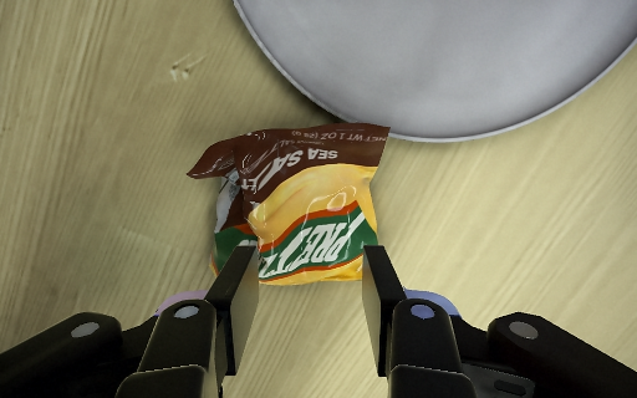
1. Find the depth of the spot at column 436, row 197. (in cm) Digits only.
23.4
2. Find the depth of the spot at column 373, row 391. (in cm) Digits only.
27.4
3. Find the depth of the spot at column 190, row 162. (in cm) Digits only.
22.8
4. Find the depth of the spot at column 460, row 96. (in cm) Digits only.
21.4
